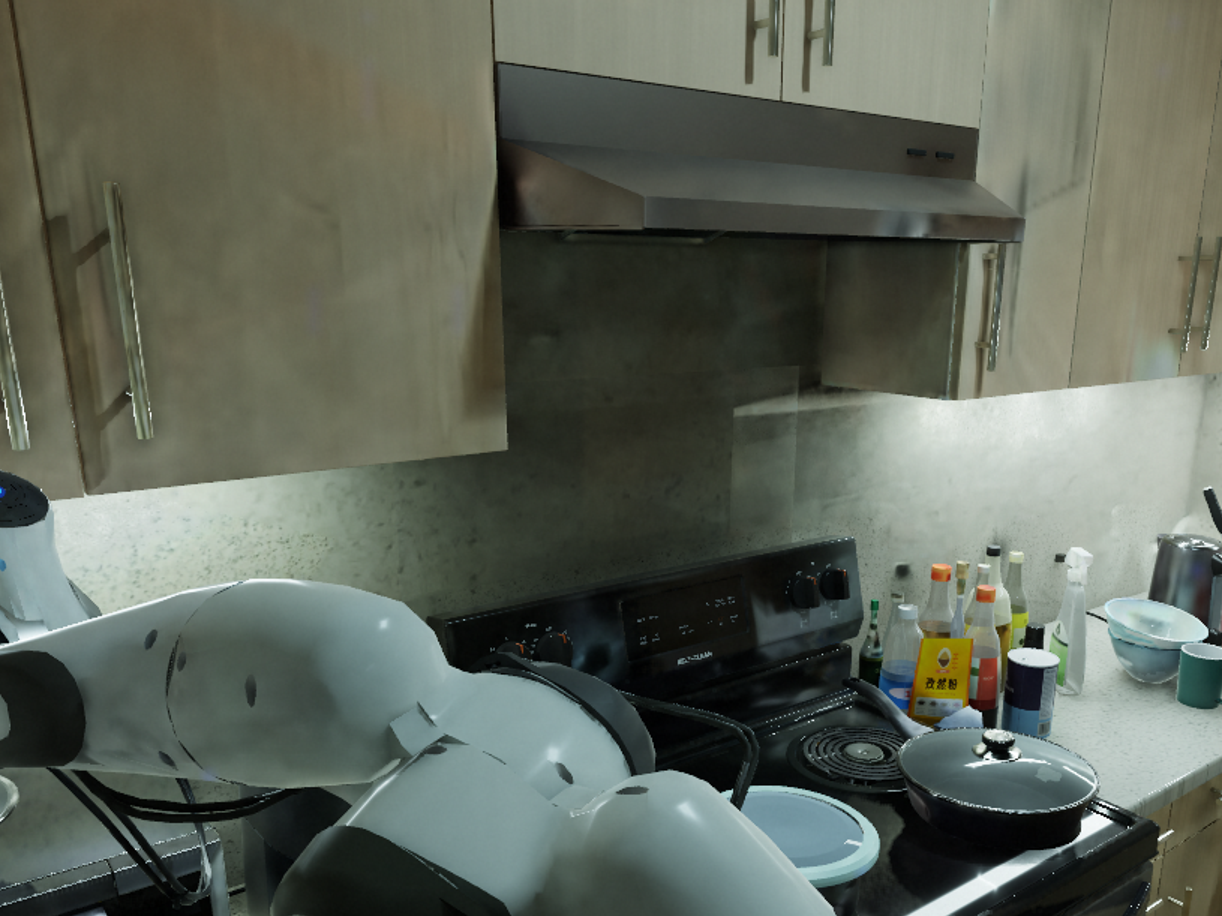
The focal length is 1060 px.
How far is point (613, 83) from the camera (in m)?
1.121
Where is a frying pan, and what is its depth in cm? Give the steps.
Position in the image: (1014, 838)
Edges: (914, 808), (1073, 830)
Apparent span = √((1073 - 914)² + (830 - 808)²) = 161 px
Physical span ≈ 20.2 cm
Distance from the camera = focal length × physical span / apparent span = 1060 × 20.2 / 161 = 133.0 cm
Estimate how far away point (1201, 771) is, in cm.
174.4
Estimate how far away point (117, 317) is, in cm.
88.2
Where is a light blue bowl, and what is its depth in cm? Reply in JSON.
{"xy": [1161, 640], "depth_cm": 201.7}
